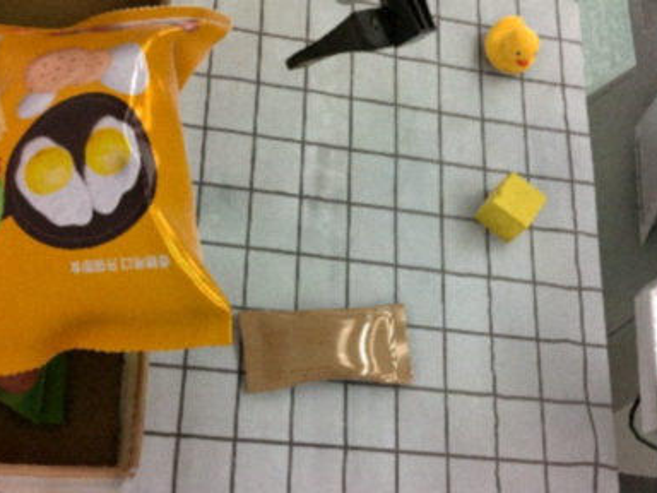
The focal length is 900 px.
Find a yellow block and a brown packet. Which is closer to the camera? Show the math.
Yellow block: at (522, 197), depth: about 70.6 cm
Brown packet: at (281, 358), depth: about 63.7 cm
Compare the depths: 63.7 < 70.6
Closer: brown packet
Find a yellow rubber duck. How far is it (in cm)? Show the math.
Pixel: (514, 48)
Opposite edges: (493, 64), (528, 29)
Apparent size = sqrt((528 - 493)^2 + (64 - 29)^2) = 49 px
Actual size: about 4.2 cm
Distance = focal length * actual size / apparent size = 900 * 4.2 / 49 = 77.1 cm
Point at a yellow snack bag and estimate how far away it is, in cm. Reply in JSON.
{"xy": [36, 154], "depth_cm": 43.3}
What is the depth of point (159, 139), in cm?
44.1
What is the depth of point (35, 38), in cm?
49.1
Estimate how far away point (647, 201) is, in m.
1.002
